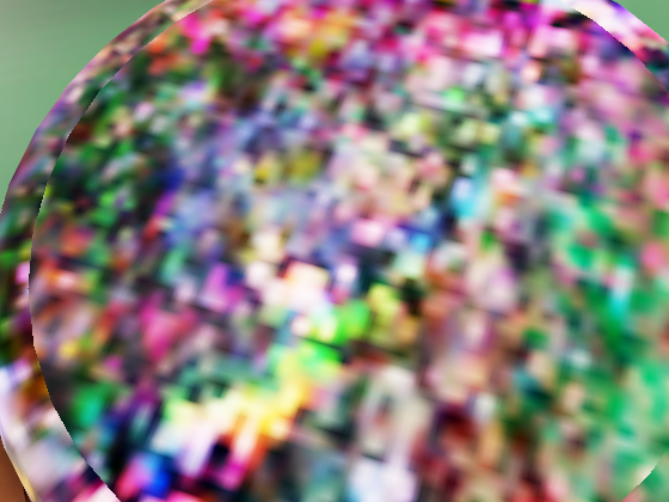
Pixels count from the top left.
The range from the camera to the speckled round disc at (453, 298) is 0.056m.
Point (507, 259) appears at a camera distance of 0.056m.
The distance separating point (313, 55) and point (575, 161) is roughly 0.029m.
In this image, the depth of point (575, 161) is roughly 0.059m.
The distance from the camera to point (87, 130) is 0.067m.
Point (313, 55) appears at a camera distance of 0.068m.
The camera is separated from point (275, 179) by 0.062m.
